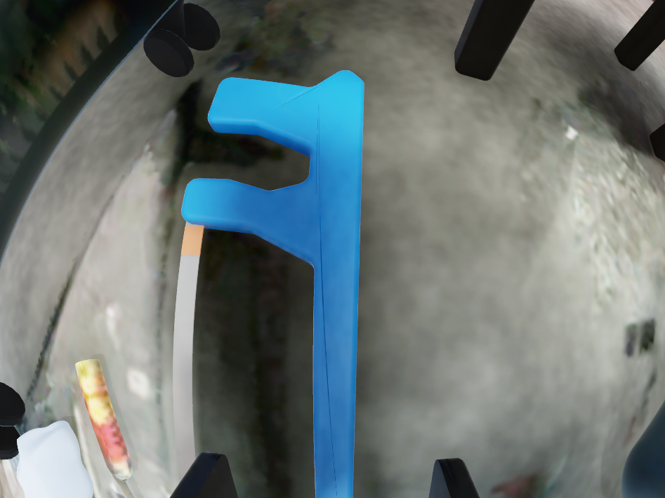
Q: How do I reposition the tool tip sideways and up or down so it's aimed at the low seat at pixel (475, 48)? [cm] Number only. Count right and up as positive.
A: 9.1, 19.9
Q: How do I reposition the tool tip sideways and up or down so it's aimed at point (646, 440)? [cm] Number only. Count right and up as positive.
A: 19.9, -6.7
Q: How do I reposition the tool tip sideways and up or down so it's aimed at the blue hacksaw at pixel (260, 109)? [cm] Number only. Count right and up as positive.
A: -5.4, 14.1
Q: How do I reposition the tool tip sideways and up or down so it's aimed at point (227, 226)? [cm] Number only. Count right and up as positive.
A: -6.4, 6.7
